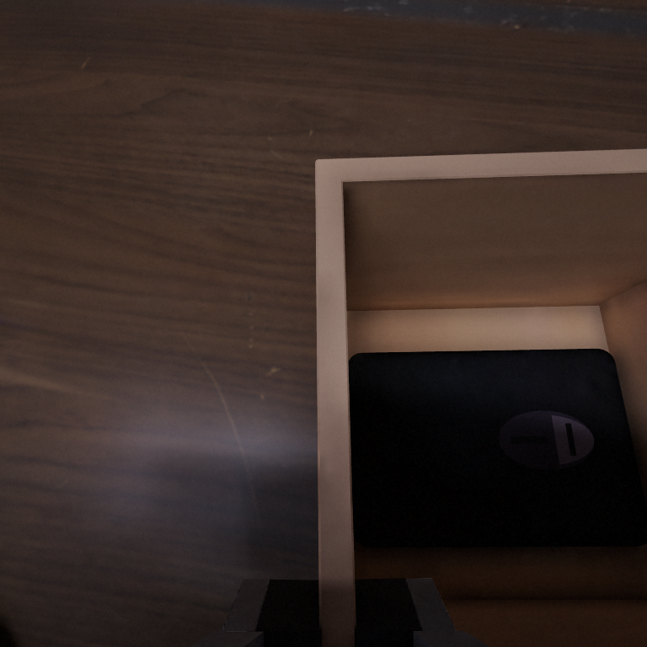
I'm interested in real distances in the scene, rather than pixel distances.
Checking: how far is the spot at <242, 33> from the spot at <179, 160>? 9.2 centimetres
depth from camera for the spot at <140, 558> 16.5 centimetres
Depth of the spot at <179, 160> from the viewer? 21.7 centimetres
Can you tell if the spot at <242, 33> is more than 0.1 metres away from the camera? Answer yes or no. yes
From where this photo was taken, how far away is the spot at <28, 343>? 19.2 centimetres
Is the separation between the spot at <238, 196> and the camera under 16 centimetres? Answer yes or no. no
